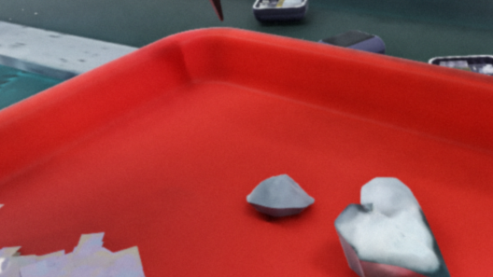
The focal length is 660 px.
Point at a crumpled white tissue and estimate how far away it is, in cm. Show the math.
Pixel: (385, 216)
Opposite edges: (345, 256), (428, 223)
Apparent size = sqrt((428 - 345)^2 + (256 - 223)^2) = 89 px
Physical size: about 3.5 cm
Depth = focal length * physical size / apparent size = 660 * 3.5 / 89 = 26.0 cm
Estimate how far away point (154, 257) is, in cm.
27.7
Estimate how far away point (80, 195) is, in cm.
32.3
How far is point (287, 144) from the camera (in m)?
0.346
